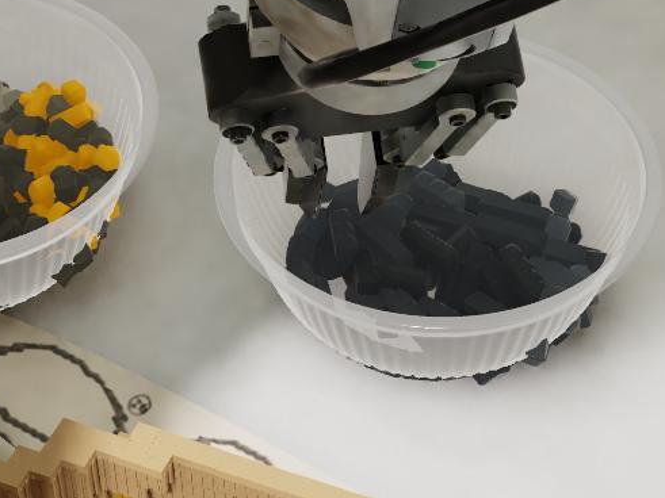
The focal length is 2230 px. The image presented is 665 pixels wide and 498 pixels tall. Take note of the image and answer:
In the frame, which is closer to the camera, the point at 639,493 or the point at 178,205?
the point at 639,493

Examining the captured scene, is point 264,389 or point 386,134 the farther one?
point 264,389

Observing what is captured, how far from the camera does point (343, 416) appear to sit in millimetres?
732

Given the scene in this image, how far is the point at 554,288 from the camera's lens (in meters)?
0.742

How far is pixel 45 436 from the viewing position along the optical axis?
2.373 ft

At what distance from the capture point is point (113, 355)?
75.2 centimetres

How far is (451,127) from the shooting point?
0.654 meters

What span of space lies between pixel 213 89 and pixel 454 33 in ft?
0.612

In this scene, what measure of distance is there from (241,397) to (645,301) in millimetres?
145

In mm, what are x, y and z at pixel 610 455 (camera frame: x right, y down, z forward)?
(90, 67, 720)

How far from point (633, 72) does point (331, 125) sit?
0.232 m

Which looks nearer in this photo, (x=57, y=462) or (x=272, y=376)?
(x=57, y=462)

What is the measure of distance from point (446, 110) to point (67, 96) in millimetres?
205

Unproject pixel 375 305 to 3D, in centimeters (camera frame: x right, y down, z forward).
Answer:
(1.5, 1.9, 75.2)

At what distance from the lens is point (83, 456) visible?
0.560 metres

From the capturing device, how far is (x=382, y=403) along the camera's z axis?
736mm

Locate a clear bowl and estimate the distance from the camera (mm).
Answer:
[22,37], 808 mm

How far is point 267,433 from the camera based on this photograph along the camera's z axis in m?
0.727
